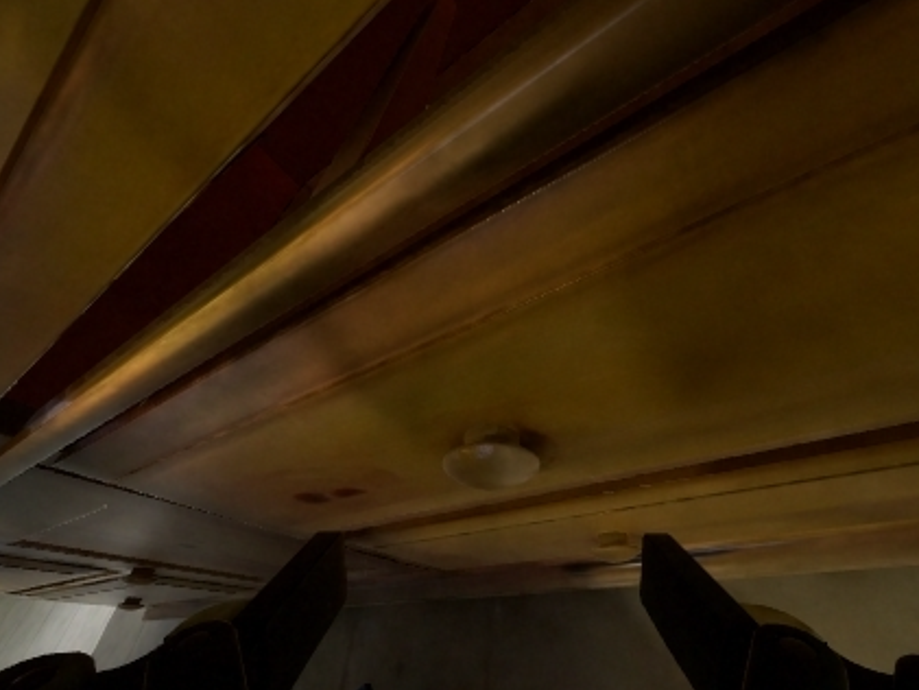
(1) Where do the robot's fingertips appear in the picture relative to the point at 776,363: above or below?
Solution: The robot's fingertips appear below the point at 776,363 in the picture.
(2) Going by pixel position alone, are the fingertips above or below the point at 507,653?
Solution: In the camera image, the fingertips are above the point at 507,653.
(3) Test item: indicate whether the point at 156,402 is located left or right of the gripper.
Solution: Hmm, left.
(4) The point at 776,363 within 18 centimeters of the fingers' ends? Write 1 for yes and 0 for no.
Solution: 1
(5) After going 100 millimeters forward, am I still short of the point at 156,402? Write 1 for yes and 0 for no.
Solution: 0
